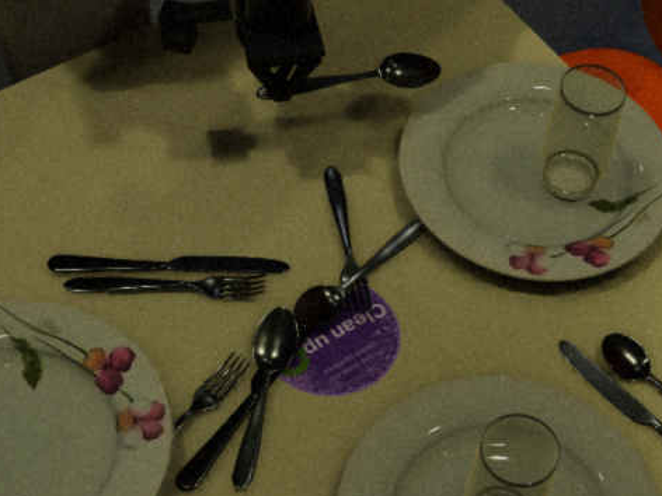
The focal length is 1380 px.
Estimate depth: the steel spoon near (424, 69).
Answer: The estimated depth of the steel spoon near (424, 69) from the camera is 1.34 m.
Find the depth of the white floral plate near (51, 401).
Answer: The white floral plate near (51, 401) has a depth from the camera of 1.17 m.
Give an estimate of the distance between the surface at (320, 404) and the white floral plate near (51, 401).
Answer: The surface at (320, 404) and the white floral plate near (51, 401) are 0.23 m apart.
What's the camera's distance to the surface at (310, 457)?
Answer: The camera sees the surface at (310, 457) at a depth of 1.17 m.
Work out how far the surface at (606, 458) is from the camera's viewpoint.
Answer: The range from the camera to the surface at (606, 458) is 1.15 m.
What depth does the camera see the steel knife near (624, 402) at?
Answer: The distance between the lens and the steel knife near (624, 402) is 1.20 m.
